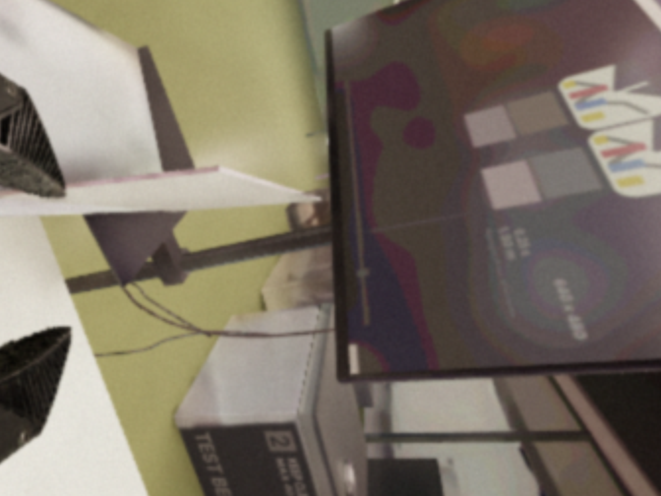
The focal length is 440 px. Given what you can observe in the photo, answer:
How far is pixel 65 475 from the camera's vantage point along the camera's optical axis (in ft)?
1.68

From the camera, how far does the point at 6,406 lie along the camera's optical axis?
105mm

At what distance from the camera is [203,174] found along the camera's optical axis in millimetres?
314

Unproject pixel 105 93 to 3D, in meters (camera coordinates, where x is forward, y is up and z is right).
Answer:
(0.562, 0.222, -0.344)

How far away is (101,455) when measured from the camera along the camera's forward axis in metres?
0.59

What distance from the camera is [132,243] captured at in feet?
1.92

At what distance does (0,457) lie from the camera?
0.10 m

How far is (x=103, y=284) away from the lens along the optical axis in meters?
0.74

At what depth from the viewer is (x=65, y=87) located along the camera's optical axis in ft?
1.58

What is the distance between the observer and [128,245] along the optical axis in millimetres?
574
